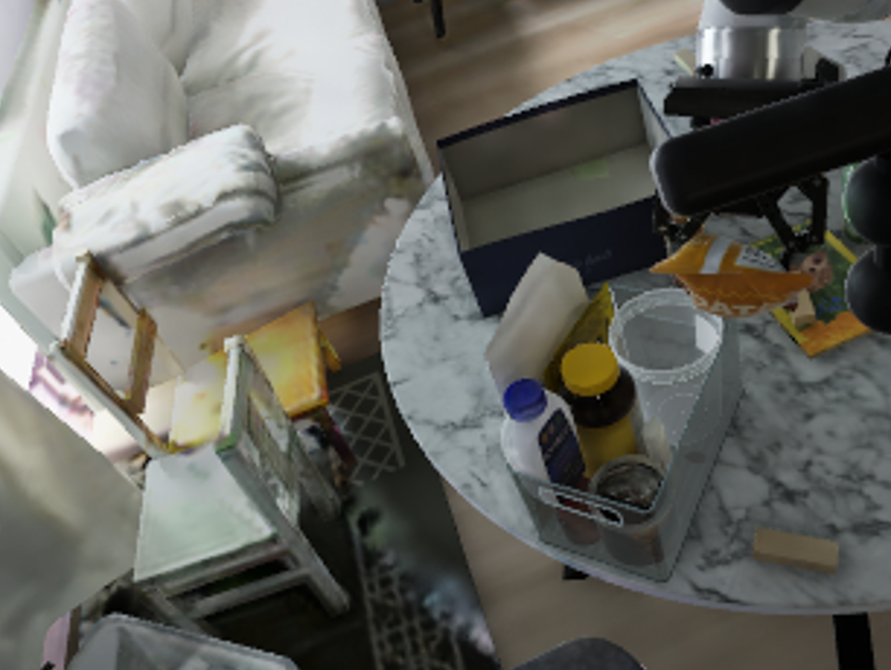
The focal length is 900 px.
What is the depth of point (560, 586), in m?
1.672
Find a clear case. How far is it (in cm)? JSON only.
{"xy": [691, 470], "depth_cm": 85.8}
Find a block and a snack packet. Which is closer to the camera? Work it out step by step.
Block: at (781, 552), depth: about 82.6 cm
Snack packet: at (735, 281), depth: about 72.9 cm
Comparison: 72.9 < 82.6
Closer to the camera: snack packet
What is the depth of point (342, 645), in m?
1.681
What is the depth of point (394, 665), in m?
1.627
